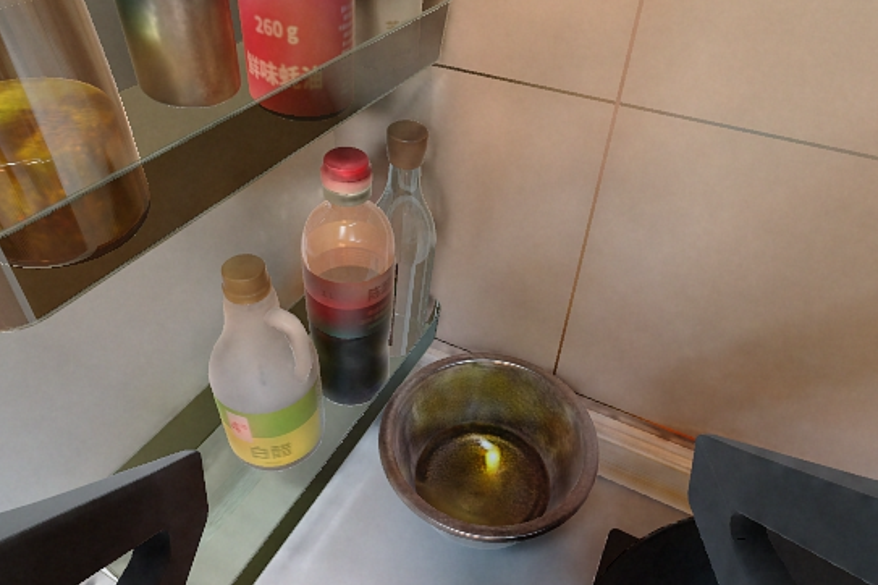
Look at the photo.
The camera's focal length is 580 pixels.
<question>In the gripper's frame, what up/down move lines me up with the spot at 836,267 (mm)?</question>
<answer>40 millimeters down</answer>
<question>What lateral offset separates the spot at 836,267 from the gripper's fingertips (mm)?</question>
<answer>274 millimeters to the right</answer>
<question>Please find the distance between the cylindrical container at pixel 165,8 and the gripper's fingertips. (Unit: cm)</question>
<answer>28.9 centimeters</answer>
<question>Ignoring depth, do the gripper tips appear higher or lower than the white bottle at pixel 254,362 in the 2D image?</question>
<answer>Lower</answer>
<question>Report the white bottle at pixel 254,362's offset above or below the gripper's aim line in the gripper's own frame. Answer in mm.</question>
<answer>110 millimeters down</answer>
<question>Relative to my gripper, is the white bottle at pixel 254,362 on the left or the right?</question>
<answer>Left</answer>
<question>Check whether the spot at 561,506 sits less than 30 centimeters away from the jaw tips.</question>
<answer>No</answer>
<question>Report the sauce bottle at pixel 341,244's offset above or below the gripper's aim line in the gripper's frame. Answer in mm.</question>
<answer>28 millimeters down</answer>
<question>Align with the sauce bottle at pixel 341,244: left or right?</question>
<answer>Left</answer>
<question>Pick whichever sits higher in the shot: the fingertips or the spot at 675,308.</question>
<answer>The spot at 675,308</answer>
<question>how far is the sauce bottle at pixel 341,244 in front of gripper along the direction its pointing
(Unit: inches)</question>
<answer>12.3 inches</answer>
